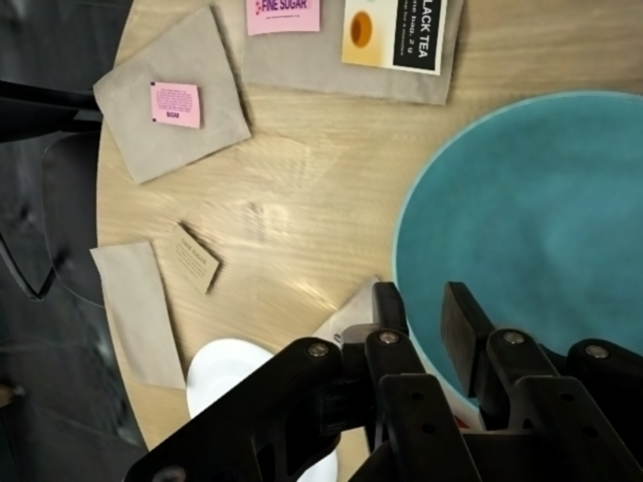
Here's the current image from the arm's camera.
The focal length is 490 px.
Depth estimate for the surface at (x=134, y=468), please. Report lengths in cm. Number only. 8.2
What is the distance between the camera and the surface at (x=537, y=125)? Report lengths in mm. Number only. 245
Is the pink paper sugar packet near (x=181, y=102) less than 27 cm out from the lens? no
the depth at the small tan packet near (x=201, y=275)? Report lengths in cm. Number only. 45.8
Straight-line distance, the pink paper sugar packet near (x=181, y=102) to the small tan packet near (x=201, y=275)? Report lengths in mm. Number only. 157
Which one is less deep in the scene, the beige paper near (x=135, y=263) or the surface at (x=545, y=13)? surface at (x=545, y=13)
